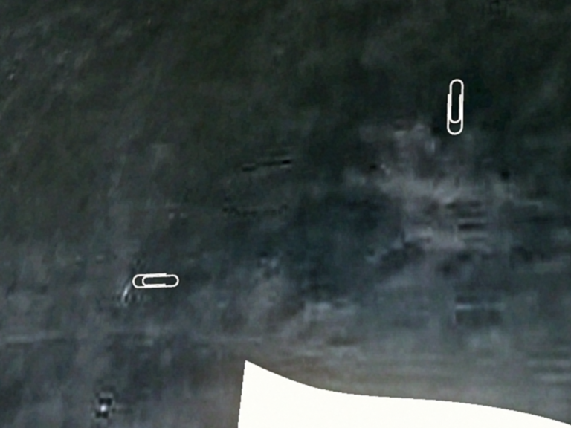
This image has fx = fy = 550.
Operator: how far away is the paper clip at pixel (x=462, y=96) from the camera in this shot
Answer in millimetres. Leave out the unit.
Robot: 270
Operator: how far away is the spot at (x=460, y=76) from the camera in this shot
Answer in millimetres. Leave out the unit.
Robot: 274
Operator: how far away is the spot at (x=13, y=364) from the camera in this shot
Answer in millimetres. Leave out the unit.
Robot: 335
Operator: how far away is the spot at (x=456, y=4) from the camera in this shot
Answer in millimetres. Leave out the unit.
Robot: 279
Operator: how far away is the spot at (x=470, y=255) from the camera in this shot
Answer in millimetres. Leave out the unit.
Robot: 263
